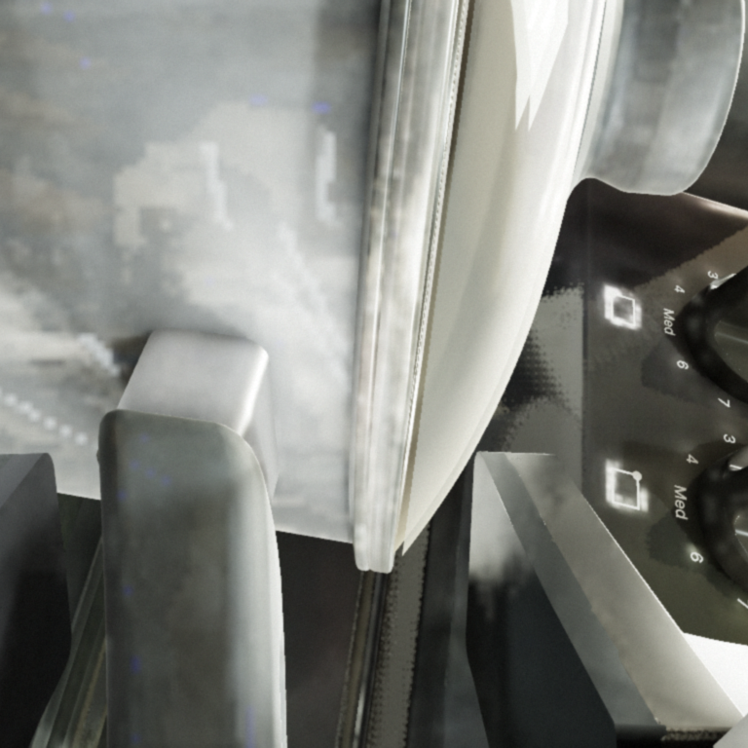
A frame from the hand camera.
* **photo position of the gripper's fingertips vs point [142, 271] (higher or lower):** Lower
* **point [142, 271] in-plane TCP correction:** Left by 14mm, then up by 23mm
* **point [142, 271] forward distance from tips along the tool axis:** 20mm
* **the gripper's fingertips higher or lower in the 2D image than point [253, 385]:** Lower
